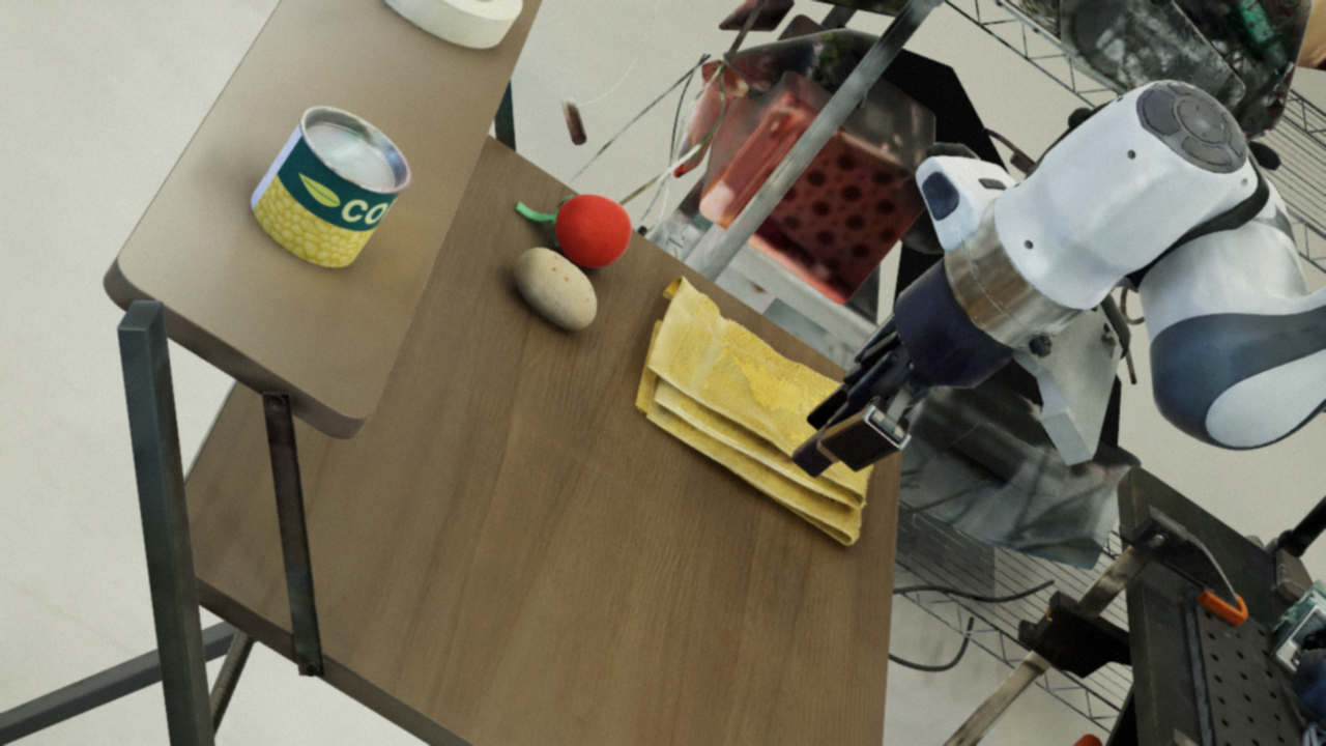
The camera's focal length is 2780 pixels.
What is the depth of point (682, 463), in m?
1.79
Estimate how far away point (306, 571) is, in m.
1.40
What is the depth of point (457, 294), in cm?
178.1
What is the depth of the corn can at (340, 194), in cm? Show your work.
Physical span ≈ 6.3 cm
Edge pixels: (278, 153), (380, 221)
Span in pixels = √((380 - 278)² + (221 - 153)²) = 123 px
Distance = focal length · physical span / span in pixels = 2780 · 6.3 / 123 = 142.4 cm
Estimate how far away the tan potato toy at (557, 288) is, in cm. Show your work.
Physical span ≈ 6.2 cm
Edge pixels: (523, 254), (590, 322)
Span in pixels = √((590 - 523)² + (322 - 254)²) = 95 px
Distance = focal length · physical span / span in pixels = 2780 · 6.2 / 95 = 181.4 cm
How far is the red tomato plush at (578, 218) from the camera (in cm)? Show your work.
Physical span ≈ 4.8 cm
Edge pixels: (555, 244), (601, 195)
Span in pixels = √((601 - 555)² + (244 - 195)²) = 67 px
Distance = focal length · physical span / span in pixels = 2780 · 4.8 / 67 = 199.2 cm
